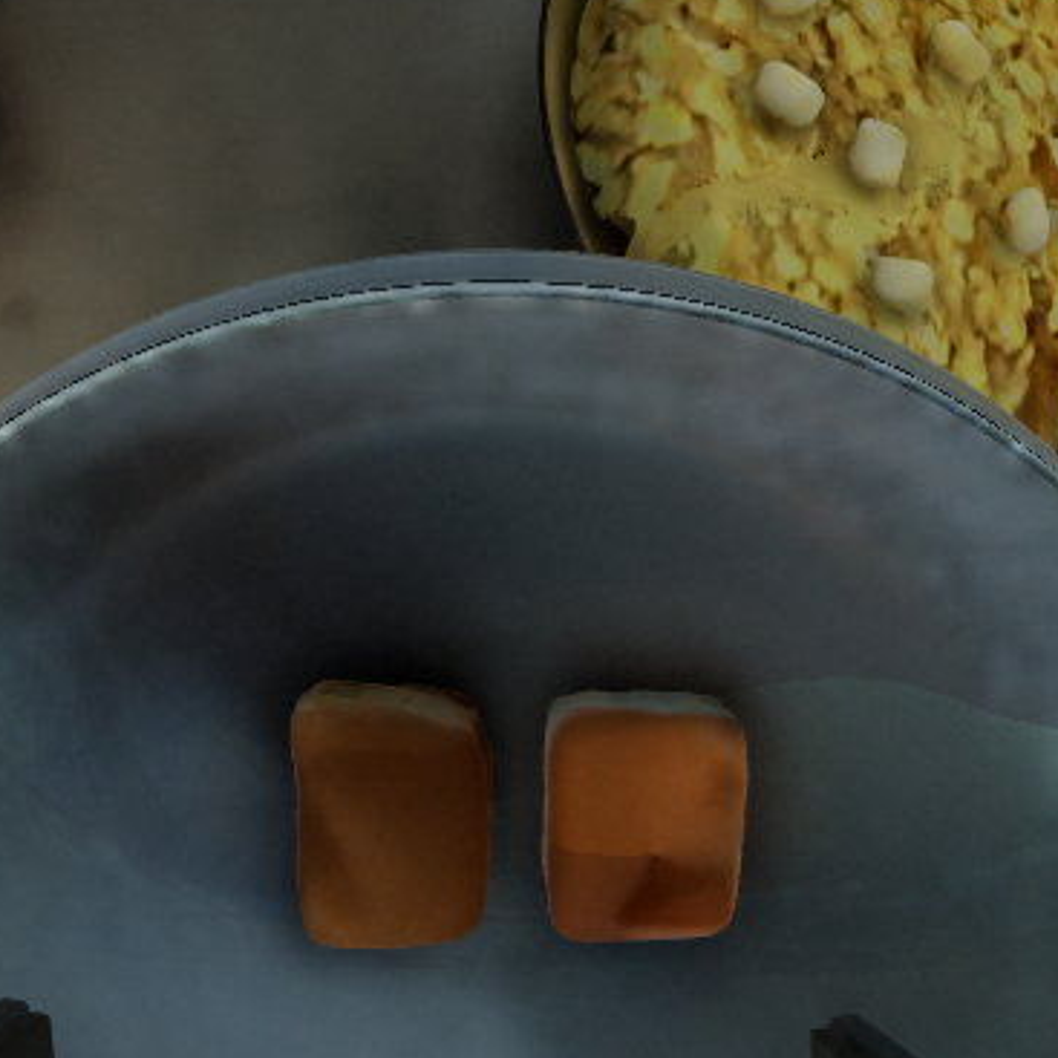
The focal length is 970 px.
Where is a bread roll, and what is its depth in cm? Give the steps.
Location: (621, 762)
Edges: (544, 817), (743, 817)
Size in the image = 743 - 544 = 199 px
Physical size ≈ 6.3 cm
Depth = focal length · physical size / size in the image = 970 · 6.3 / 199 = 30.7 cm
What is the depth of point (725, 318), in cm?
12.4
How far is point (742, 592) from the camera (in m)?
0.287
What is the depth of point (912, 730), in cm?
26.0
